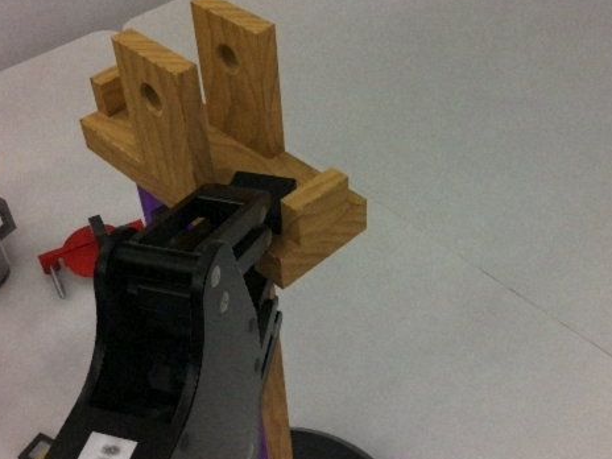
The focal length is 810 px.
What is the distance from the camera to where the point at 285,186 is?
23.4 centimetres

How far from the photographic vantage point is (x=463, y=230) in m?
0.690

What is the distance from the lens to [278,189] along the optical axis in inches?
9.17

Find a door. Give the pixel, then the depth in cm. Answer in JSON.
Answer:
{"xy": [78, 256], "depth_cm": 66.0}

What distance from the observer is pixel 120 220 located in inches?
28.21

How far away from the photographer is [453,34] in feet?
3.021

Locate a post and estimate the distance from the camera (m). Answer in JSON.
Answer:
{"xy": [193, 145], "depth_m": 0.227}

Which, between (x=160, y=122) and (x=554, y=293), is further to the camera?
(x=554, y=293)

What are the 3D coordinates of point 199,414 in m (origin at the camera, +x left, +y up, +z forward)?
(0.023, -0.040, 0.174)

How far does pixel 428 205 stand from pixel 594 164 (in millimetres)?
163

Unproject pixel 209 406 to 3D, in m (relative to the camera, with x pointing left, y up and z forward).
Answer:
(0.021, -0.039, 0.179)

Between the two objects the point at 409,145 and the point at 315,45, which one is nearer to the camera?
the point at 409,145

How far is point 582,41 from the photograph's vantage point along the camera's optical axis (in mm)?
897

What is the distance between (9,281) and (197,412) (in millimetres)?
543

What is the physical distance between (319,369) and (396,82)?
1.254ft

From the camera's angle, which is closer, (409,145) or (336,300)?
(336,300)

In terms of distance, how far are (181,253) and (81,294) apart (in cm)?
50.9

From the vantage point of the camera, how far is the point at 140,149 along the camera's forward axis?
0.252 metres

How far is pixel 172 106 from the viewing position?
0.726 ft
